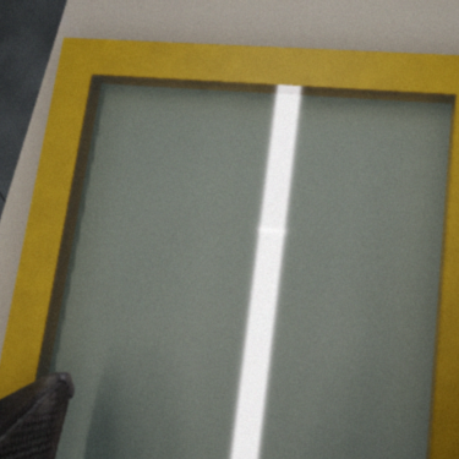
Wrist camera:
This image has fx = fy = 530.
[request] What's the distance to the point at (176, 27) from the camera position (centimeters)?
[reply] 12.8
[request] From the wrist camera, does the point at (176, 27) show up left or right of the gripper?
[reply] left
